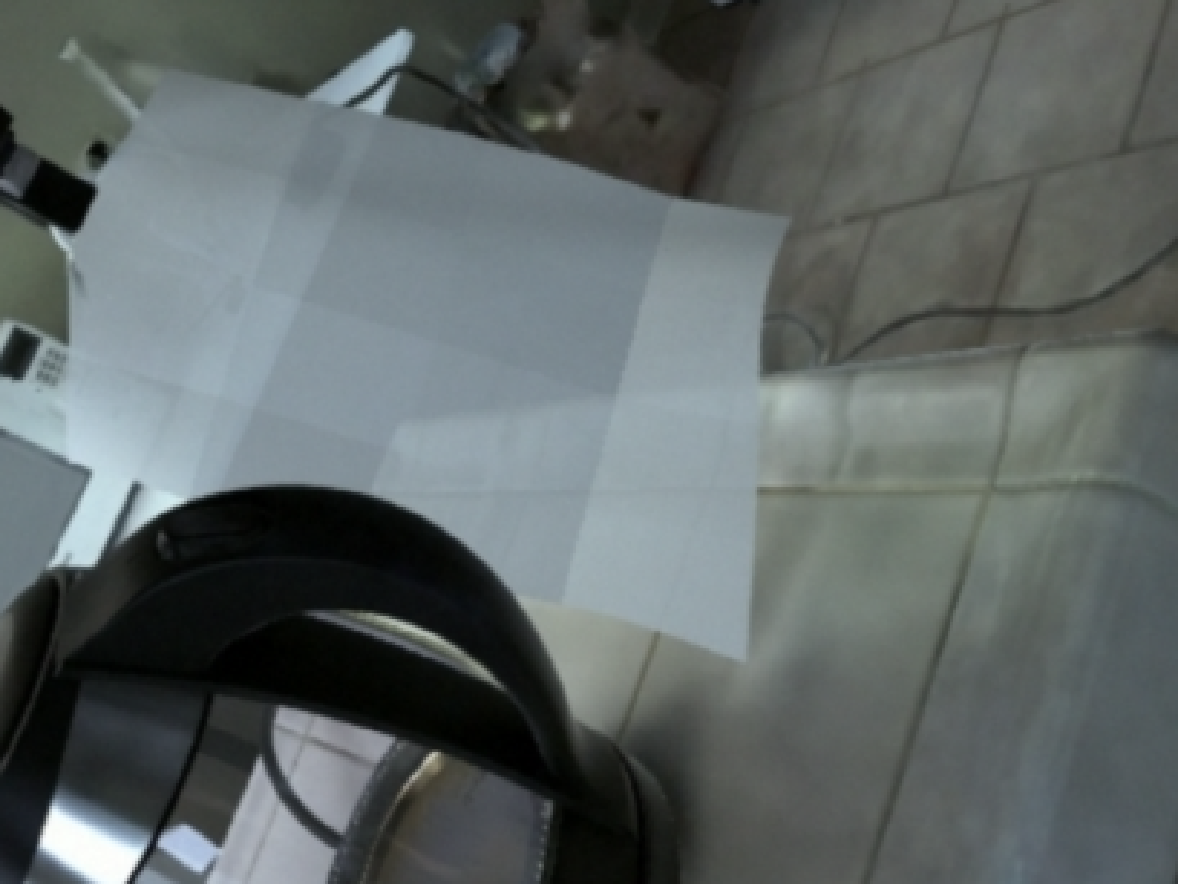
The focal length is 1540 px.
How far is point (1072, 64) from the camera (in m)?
2.074
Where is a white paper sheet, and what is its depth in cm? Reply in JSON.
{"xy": [479, 390], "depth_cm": 61.3}
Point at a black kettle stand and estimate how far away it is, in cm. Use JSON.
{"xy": [655, 799], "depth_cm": 56.0}
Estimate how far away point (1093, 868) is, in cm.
43.2
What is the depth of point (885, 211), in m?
2.300
